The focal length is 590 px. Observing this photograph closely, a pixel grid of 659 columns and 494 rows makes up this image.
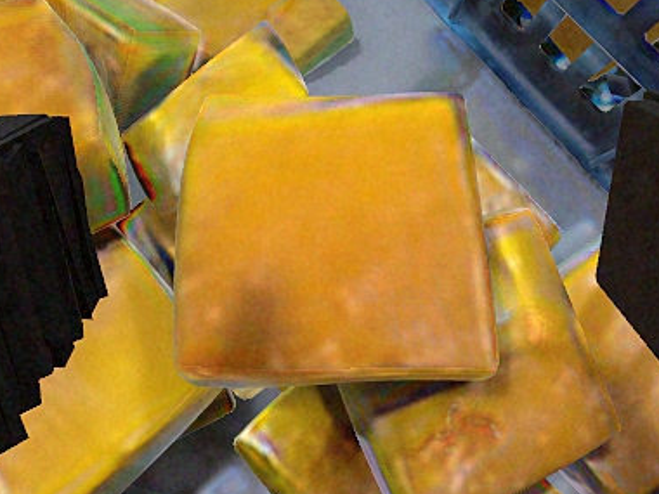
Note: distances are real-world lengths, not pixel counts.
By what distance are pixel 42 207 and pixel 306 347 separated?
0.253ft

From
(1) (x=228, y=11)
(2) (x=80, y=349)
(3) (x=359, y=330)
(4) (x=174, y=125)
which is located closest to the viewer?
(3) (x=359, y=330)

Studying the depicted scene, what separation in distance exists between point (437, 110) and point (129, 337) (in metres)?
0.11

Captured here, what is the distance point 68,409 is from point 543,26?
218mm

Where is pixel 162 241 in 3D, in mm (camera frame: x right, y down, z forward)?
(-58, -2, 202)

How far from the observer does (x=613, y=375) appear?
0.21 metres

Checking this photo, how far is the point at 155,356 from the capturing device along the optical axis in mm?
177

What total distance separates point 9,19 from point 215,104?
7.1 cm

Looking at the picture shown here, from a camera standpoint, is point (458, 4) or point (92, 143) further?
point (458, 4)

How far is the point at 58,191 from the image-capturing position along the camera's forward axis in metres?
0.07

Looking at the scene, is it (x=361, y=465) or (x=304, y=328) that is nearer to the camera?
(x=304, y=328)

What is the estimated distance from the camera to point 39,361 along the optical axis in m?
0.07

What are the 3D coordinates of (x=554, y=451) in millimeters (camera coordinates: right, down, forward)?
(68, 61, 182)

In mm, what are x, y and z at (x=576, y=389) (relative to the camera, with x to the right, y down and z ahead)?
(76, 43, 185)

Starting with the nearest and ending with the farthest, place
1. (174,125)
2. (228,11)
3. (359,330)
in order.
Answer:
1. (359,330)
2. (174,125)
3. (228,11)

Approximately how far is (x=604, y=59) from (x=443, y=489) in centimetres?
16.2

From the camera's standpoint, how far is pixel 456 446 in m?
0.18

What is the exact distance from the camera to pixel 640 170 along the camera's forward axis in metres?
0.07

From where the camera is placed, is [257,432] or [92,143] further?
[257,432]

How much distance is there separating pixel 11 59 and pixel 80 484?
0.397ft

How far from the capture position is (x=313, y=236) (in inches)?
5.75

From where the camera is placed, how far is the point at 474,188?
0.15m

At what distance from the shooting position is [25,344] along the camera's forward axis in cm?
6.5
